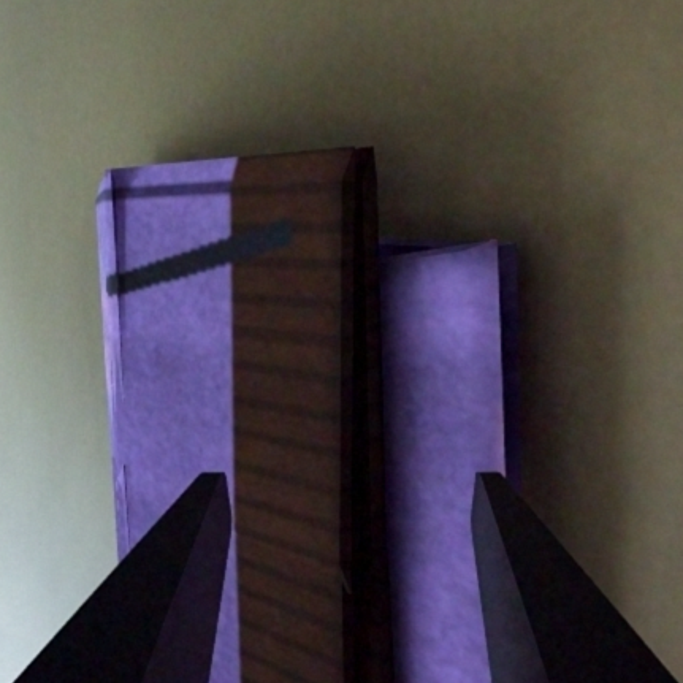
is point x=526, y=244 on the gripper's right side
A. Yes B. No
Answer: A.
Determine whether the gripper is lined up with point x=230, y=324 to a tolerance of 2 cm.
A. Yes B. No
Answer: B.
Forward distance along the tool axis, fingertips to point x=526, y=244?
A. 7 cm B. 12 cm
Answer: A.
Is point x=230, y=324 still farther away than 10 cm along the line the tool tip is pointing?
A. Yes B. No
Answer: B.
